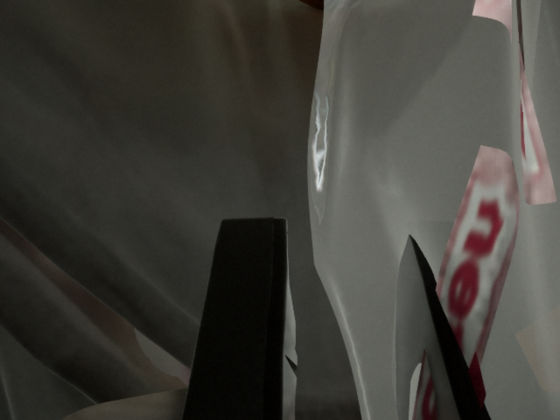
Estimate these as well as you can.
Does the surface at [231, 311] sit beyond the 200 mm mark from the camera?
no
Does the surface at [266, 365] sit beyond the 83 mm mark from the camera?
no
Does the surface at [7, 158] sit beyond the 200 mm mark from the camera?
yes
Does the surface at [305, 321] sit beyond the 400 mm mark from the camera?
no
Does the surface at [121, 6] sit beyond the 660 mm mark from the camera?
no
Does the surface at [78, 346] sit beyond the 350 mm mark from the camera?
no
